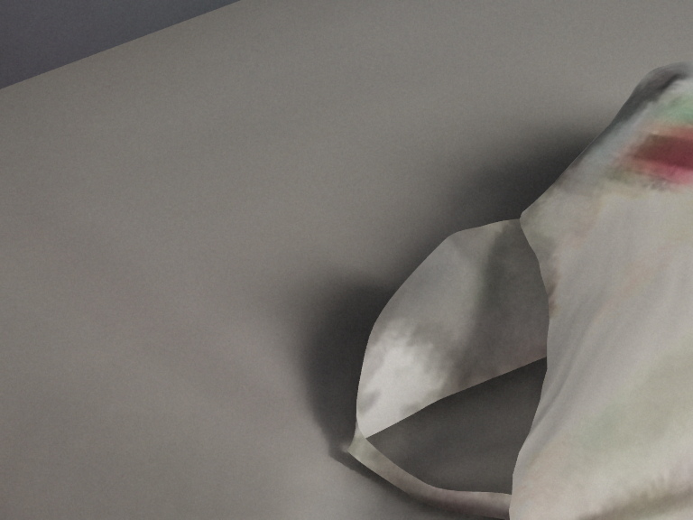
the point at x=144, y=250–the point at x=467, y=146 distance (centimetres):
17.3
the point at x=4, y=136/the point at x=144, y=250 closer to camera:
point at x=144, y=250
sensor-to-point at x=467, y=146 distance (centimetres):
67.5
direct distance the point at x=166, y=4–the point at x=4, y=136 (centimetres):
15.6
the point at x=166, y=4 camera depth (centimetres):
82.2
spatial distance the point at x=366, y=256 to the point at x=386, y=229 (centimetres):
2.4
